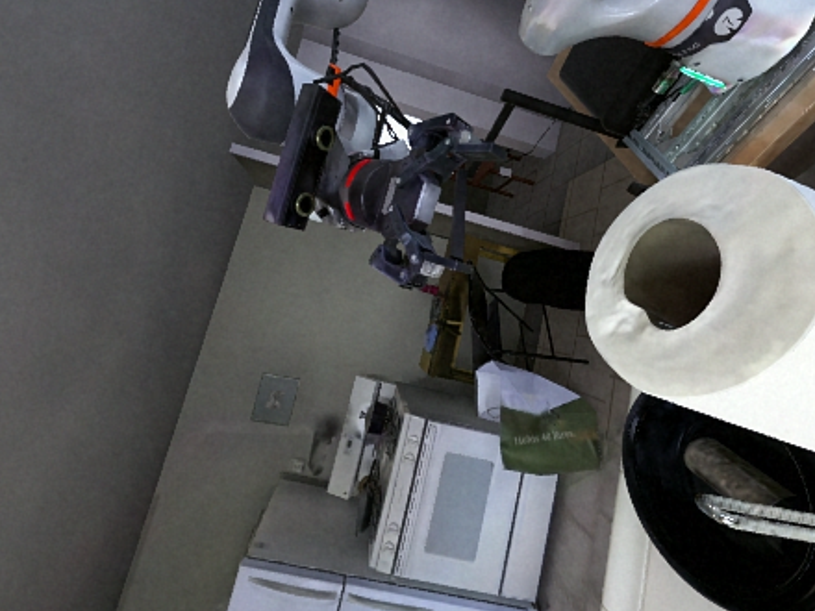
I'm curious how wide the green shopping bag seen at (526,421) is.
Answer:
1.9 feet
